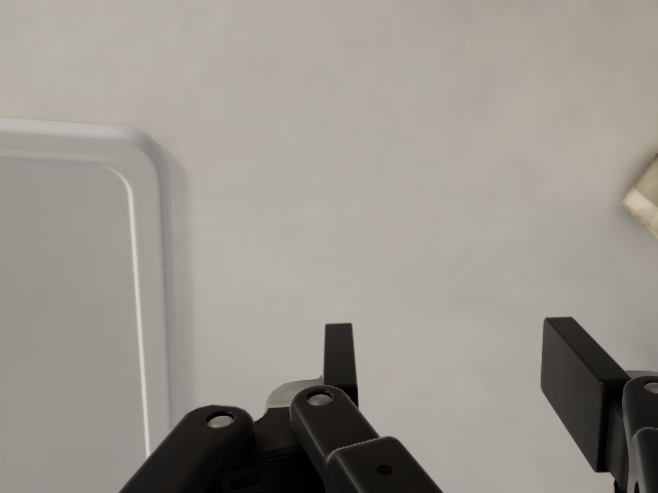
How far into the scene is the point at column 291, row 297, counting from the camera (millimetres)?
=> 322
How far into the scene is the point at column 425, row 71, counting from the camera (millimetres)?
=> 271
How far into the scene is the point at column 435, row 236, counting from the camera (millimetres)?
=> 307
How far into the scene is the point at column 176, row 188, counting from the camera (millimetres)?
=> 295
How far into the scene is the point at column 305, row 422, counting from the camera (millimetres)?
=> 112
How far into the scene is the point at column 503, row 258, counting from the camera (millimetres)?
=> 313
